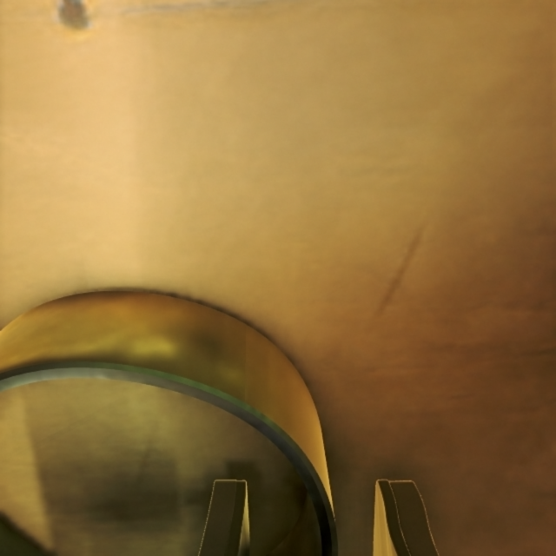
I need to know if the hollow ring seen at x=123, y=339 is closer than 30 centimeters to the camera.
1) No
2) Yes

2)

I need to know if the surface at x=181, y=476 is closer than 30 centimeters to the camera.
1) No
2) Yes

2)

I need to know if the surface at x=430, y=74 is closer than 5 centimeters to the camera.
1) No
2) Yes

1)

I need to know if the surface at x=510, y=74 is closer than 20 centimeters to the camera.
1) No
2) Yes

2)

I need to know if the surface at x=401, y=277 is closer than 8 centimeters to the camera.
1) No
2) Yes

1)

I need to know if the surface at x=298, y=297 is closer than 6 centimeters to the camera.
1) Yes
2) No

2)

